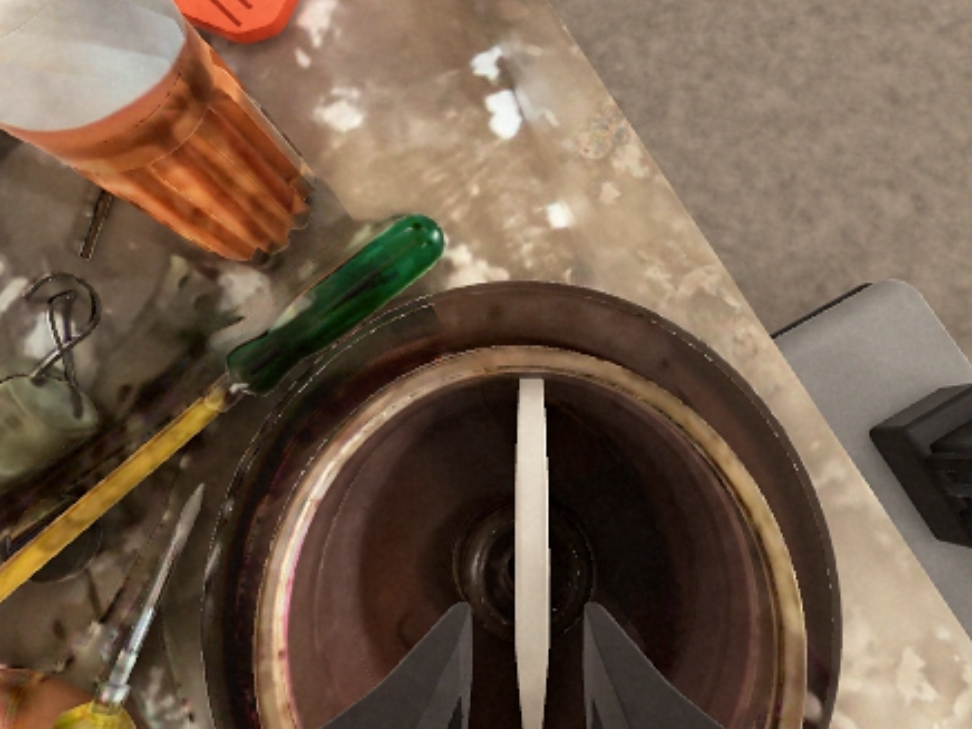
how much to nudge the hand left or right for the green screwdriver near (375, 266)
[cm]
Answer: Probably 5.8 centimetres to the left.
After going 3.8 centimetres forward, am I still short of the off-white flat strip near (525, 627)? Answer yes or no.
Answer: yes
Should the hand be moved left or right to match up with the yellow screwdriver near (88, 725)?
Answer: My answer: left.
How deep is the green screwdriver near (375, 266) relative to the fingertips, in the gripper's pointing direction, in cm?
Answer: 12.2 centimetres more.
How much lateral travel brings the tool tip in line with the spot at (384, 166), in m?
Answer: 0.063 metres to the left to line up with the spot at (384, 166).
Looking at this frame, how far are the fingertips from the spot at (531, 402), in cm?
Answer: 8.2 centimetres from the fingertips.
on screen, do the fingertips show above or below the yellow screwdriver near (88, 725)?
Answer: In the shot, the fingertips are above the yellow screwdriver near (88, 725).
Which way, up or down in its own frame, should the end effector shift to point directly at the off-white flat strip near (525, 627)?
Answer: In the gripper's frame, pointing straight at the off-white flat strip near (525, 627) requires the gripper to move down.
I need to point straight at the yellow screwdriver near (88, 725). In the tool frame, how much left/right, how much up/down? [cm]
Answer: Aligning the claw with the yellow screwdriver near (88, 725) in the gripper's frame takes 13.4 centimetres to the left and 7.9 centimetres down.
